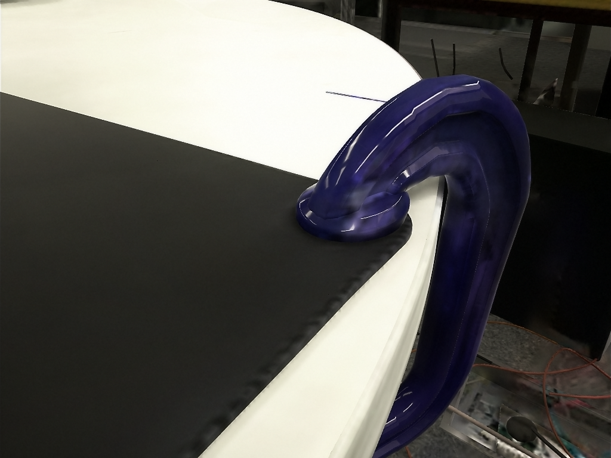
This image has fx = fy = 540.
the spot at (316, 354) camera depth ... 0.120m
the spot at (370, 352) camera depth ... 0.121m
the blue clamp at (469, 267) camera depth ... 0.218m
the spot at (120, 40) camera depth ... 0.426m
the spot at (257, 126) camera depth ... 0.251m
the spot at (37, 61) camera depth ... 0.366m
estimated depth of the spot at (298, 315) ... 0.129m
